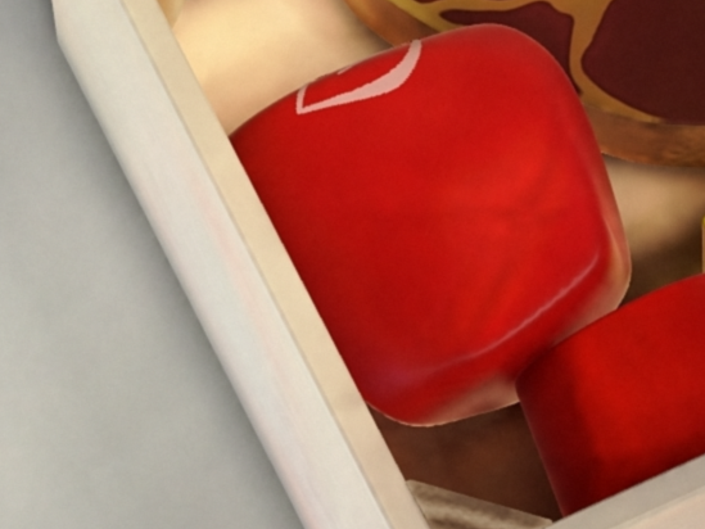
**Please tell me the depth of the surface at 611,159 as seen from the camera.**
~76.4cm

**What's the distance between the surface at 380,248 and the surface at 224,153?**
~2.7cm

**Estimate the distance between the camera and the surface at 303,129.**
~71.7cm

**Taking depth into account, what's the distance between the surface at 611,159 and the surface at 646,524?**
~10.1cm

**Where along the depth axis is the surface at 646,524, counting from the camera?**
~67.6cm

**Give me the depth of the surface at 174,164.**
~72.2cm

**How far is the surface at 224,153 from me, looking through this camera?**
~69.9cm

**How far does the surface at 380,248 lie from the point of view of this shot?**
~71.0cm

